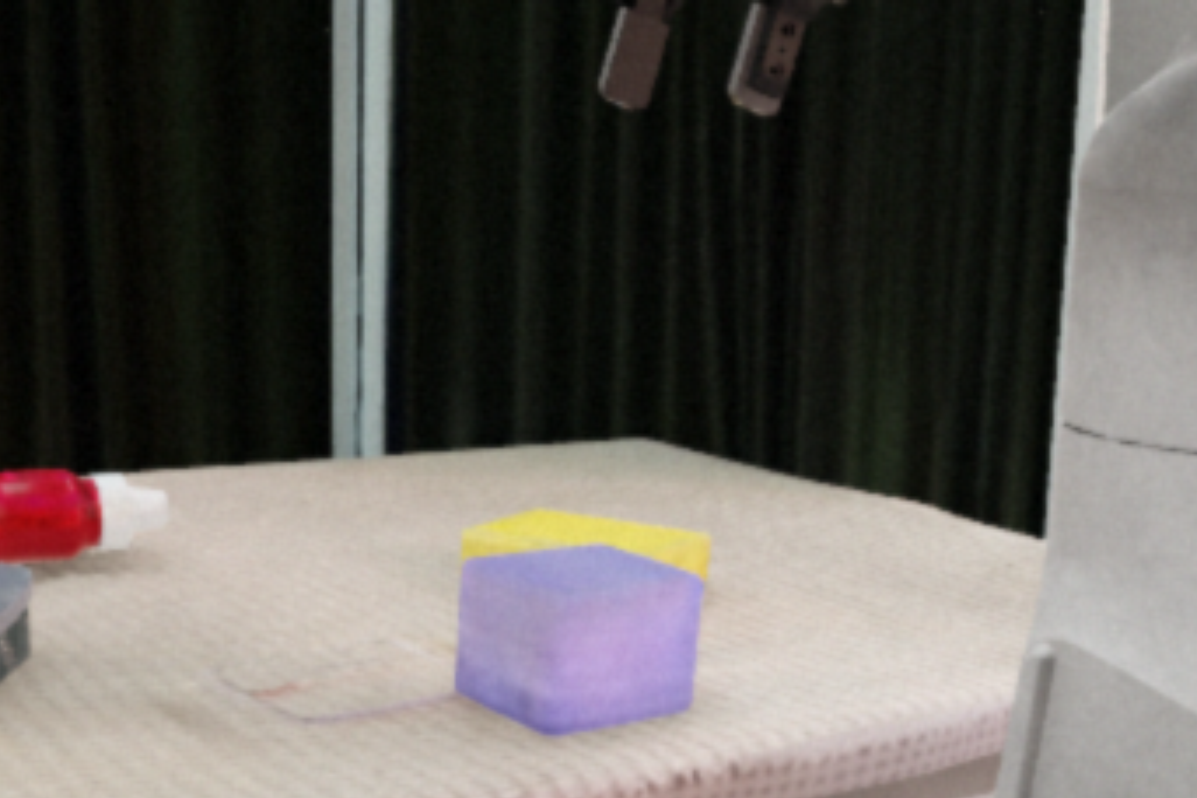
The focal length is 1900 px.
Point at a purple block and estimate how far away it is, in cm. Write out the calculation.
Pixel: (544, 673)
Endpoints: (458, 638), (695, 638)
Apparent size = 695 − 458 = 237 px
Actual size ≈ 9.2 cm
Depth = focal length × actual size ÷ apparent size = 1900 × 9.2 ÷ 237 = 73.8 cm
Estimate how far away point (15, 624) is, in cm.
74.8
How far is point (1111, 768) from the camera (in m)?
0.50
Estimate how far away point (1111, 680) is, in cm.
50.1
